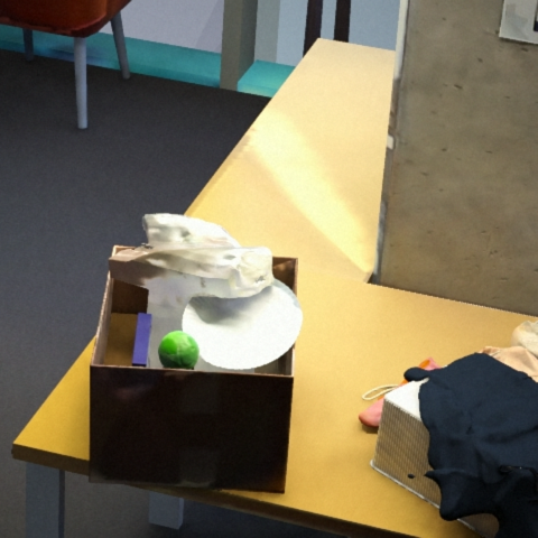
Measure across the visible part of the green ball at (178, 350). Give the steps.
Physical size ≈ 7.7 cm
Edges: (158, 350), (199, 350)
Size in the image = 199 - 158 = 41 px
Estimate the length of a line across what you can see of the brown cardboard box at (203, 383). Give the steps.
Physical size ≈ 37.7 cm
Edges: (89, 376), (292, 390)
Size in the image = √((292 - 89)² + (390 - 376)²) = 203 px
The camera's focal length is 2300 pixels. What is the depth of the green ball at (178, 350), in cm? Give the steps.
Depth = focal length × physical size / size in the image = 2300 × 7.7 / 41 = 432.0 cm
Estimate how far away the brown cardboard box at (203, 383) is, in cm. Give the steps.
Depth = focal length × physical size / size in the image = 2300 × 37.7 / 203 = 427.1 cm
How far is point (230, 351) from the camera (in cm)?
436.1
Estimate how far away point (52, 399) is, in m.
4.66
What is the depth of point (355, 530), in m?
4.32
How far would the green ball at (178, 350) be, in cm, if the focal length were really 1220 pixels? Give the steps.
Depth = focal length × physical size / size in the image = 1220 × 7.7 / 41 = 229.1 cm
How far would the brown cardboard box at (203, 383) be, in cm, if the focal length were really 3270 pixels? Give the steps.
Depth = focal length × physical size / size in the image = 3270 × 37.7 / 203 = 607.3 cm
